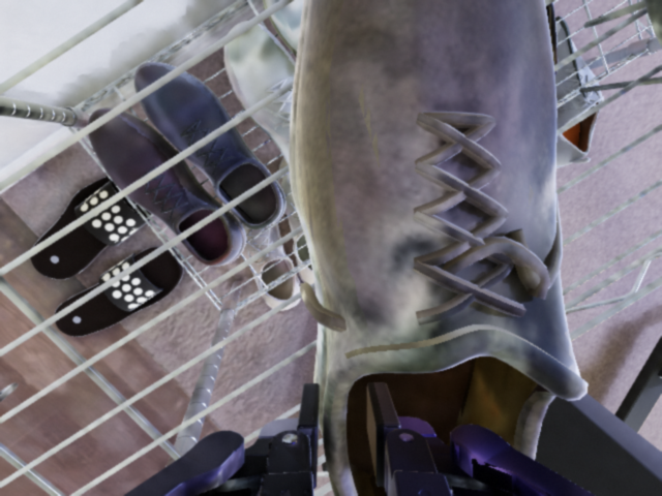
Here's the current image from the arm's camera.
A string stretched from the point at [443, 226] to the shoe rack @ [231, 306] would measure 60 centimeters.
Looking through the camera, the shoe rack @ [231, 306] is about 64 centimeters away.
The z-distance from the camera to the point at [330, 392] is 12 centimeters.
By my estimate, the point at [489, 476] is 9 centimeters from the camera.
From the lens, the point at [655, 186] is about 21 centimeters away.
